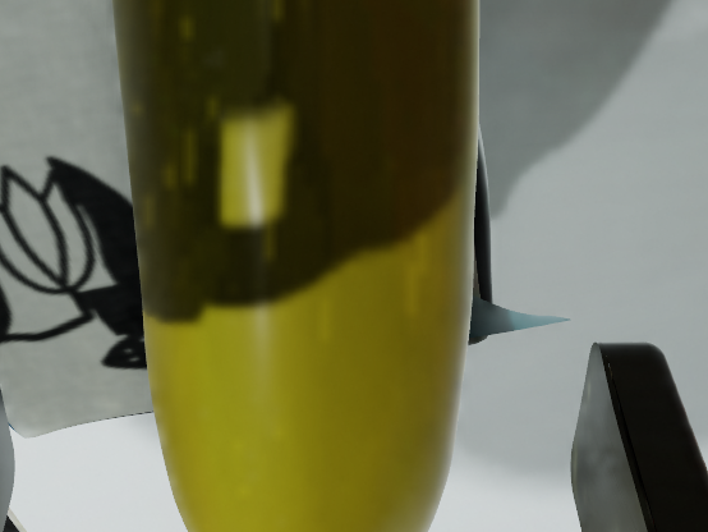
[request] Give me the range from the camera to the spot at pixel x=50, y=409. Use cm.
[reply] 18.2 centimetres
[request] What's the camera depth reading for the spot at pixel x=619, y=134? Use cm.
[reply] 25.2 centimetres
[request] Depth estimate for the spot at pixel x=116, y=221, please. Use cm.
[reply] 16.2 centimetres
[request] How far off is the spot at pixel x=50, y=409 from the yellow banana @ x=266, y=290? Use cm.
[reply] 7.3 centimetres
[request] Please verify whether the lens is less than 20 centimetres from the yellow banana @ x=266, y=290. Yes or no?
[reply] yes
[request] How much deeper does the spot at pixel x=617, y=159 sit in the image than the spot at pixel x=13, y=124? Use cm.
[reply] 10.4 centimetres
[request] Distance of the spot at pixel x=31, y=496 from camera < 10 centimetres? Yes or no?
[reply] no
